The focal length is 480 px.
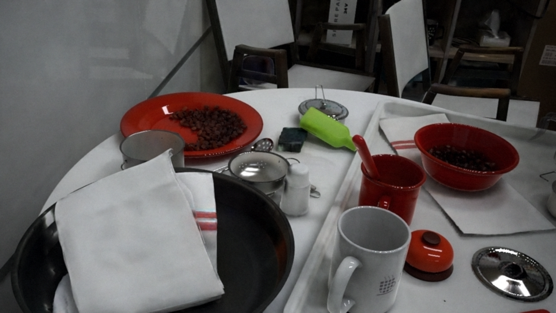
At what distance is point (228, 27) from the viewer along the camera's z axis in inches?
76.01

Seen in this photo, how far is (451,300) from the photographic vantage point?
22.63 inches

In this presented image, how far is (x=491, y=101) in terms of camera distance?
1918 mm

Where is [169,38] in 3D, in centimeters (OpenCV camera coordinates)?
(-34.4, -37.3, 153.4)

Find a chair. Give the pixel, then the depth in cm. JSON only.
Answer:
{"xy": [399, 61], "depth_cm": 175.8}

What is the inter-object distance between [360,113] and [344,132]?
6.57 inches

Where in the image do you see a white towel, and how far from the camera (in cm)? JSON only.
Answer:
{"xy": [111, 244], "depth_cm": 52.5}

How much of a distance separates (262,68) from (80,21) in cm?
100.4

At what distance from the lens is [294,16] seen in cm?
253.5

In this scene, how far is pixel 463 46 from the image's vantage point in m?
1.936

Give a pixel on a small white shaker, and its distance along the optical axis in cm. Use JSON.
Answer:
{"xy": [299, 177], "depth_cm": 67.7}

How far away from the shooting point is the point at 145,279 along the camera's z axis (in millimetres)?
519

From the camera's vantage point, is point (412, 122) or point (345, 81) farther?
point (345, 81)

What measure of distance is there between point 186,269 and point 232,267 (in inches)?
3.17

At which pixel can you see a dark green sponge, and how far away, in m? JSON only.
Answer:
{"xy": [294, 144], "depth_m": 0.854}

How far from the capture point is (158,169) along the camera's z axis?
57.8cm

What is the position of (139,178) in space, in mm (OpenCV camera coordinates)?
(-163, 26, 566)

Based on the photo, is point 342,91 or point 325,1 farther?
point 325,1

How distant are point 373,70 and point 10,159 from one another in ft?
6.427

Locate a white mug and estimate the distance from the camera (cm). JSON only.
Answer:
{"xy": [378, 241], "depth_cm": 58.2}

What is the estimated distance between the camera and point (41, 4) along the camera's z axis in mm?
826
